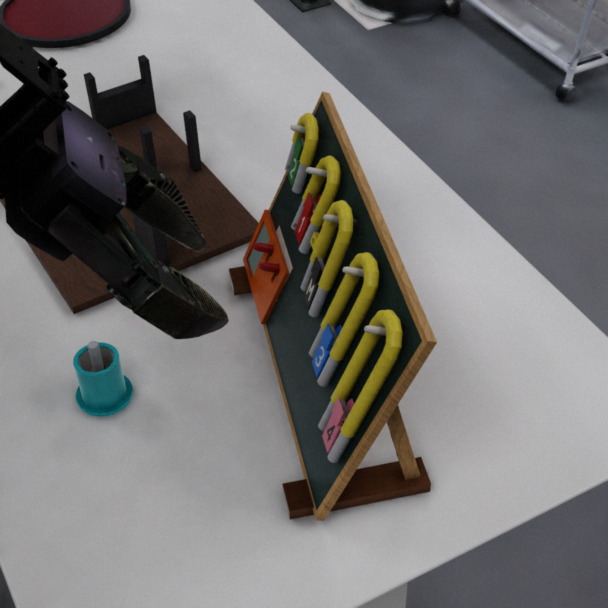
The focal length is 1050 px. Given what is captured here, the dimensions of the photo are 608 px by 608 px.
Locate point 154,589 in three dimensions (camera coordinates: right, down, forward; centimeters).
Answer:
(-12.2, 23.2, 85.4)

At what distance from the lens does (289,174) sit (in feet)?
3.350

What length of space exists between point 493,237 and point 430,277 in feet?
0.321

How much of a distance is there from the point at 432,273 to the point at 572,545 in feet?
2.843

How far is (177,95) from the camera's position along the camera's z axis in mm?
1379

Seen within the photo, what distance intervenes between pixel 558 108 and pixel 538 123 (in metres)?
0.093

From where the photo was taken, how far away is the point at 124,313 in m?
1.087

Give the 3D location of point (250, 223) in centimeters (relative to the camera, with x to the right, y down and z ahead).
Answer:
(-5.9, -8.9, 116.8)

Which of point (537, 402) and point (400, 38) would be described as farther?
point (400, 38)

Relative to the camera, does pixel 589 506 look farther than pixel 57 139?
Yes

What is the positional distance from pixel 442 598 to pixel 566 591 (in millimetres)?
204

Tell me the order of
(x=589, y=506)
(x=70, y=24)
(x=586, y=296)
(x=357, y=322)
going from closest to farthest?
(x=357, y=322), (x=70, y=24), (x=589, y=506), (x=586, y=296)

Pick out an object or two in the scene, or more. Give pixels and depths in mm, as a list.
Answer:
- yellow u-shaped tube (353, 323): 848 mm
- cup (99, 392): 970 mm

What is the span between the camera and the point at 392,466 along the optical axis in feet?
3.016

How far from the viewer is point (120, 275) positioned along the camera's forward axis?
618 millimetres

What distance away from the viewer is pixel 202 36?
1487mm

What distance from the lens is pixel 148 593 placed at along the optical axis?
2.793 feet

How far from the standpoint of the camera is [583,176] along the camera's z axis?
2534 millimetres
